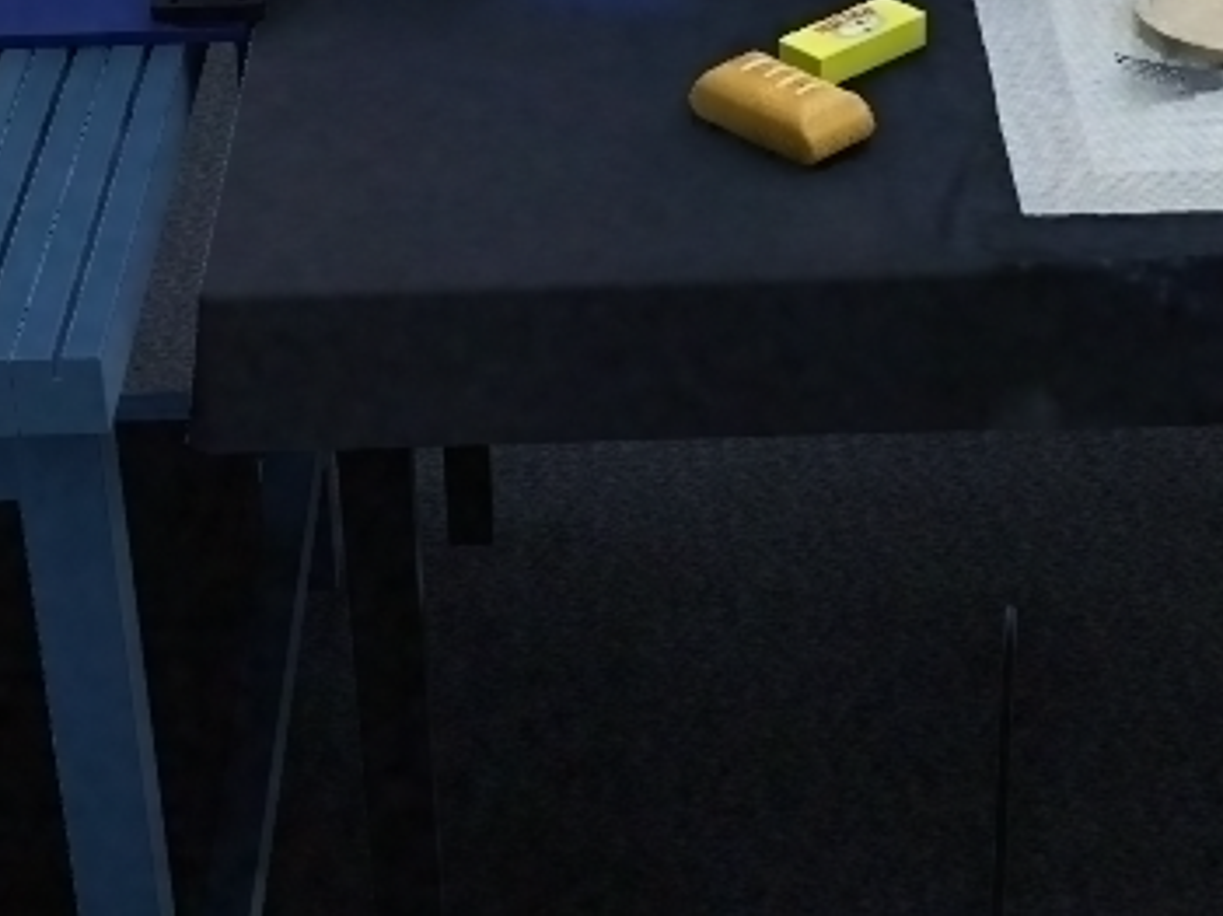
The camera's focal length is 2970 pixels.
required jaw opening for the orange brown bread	0.05 m
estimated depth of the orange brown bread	1.60 m
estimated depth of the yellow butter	1.67 m
